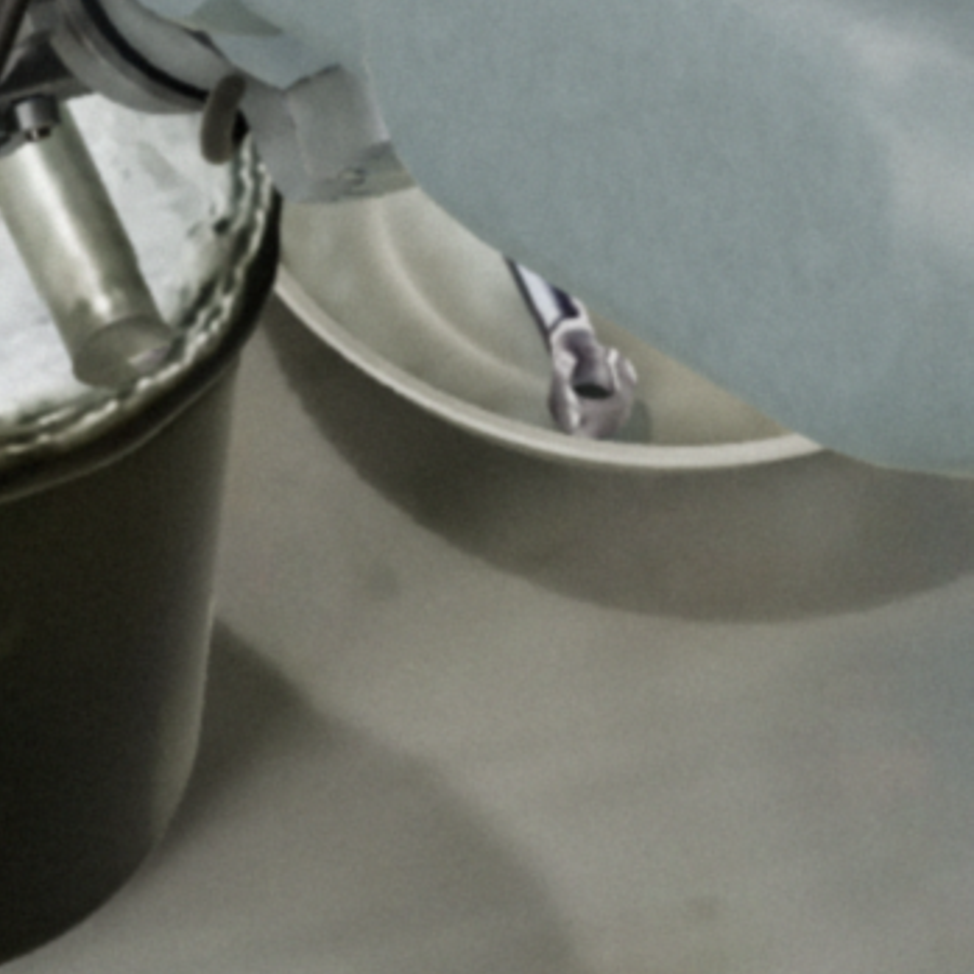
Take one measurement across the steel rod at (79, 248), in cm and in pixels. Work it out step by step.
True span: about 2.3 cm
Endpoints: (28, 272), (125, 228)
Apparent span = sqrt((125 - 28)^2 + (272 - 228)^2) = 107 px
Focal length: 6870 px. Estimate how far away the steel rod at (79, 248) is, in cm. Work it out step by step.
Depth = focal length * true span / apparent span = 6870 * 2.3 / 107 = 147.7 cm
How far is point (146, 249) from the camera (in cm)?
148.3
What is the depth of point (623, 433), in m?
1.717
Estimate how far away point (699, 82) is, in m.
1.028
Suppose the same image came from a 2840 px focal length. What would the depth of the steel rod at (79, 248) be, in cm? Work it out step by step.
Depth = focal length * true span / apparent span = 2840 * 2.3 / 107 = 61.0 cm
